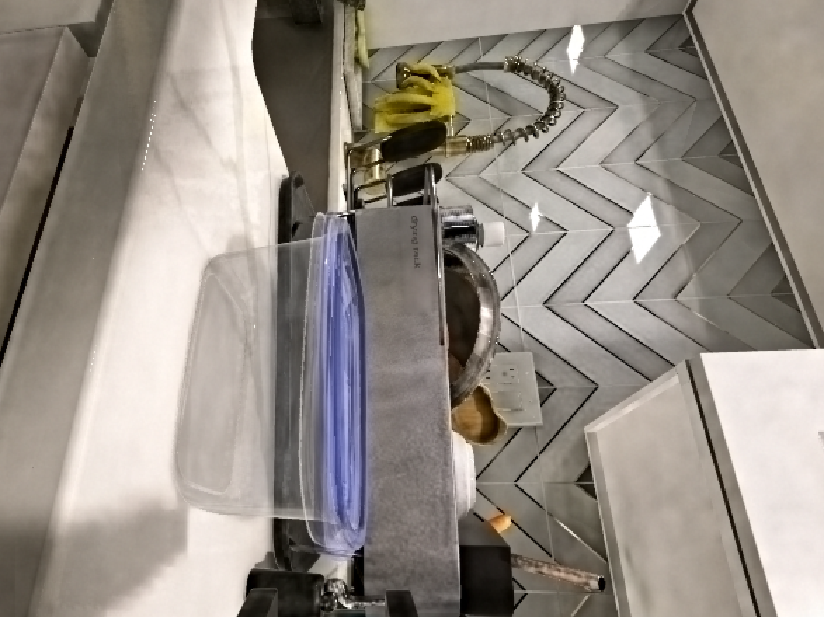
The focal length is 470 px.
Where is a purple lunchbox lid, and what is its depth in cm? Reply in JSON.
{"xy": [340, 544], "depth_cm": 18.7}
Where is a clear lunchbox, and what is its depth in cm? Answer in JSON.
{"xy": [273, 304], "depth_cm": 21.2}
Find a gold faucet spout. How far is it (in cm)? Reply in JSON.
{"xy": [477, 146], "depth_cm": 85.2}
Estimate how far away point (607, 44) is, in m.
1.04
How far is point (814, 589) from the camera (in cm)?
36.2
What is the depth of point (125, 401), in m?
0.17
